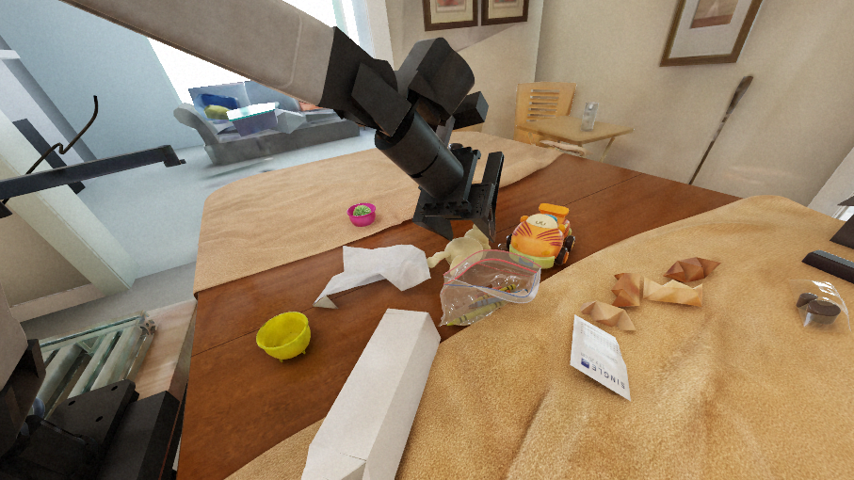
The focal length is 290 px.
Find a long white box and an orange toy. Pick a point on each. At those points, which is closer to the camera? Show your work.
Long white box: at (401, 341), depth ≈ 31.5 cm
Orange toy: at (554, 232), depth ≈ 44.1 cm
Compare the depths: 31.5 < 44.1
Closer to the camera: long white box
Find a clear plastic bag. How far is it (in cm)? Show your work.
Location: (484, 265)
Opposite edges: (440, 301), (536, 263)
Span in pixels = √((536 − 440)² + (301 − 263)²) = 103 px
Physical span ≈ 13.4 cm
Depth = focal length × physical span ÷ span in pixels = 290 × 13.4 ÷ 103 = 37.7 cm
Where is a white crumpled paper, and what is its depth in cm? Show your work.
Location: (399, 262)
Opposite edges: (330, 279), (425, 254)
Span in pixels = √((425 − 330)² + (279 − 254)²) = 98 px
Physical span ≈ 16.0 cm
Depth = focal length × physical span ÷ span in pixels = 290 × 16.0 ÷ 98 = 47.3 cm
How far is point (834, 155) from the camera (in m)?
1.239
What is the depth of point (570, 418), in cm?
26.5
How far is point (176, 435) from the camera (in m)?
0.405
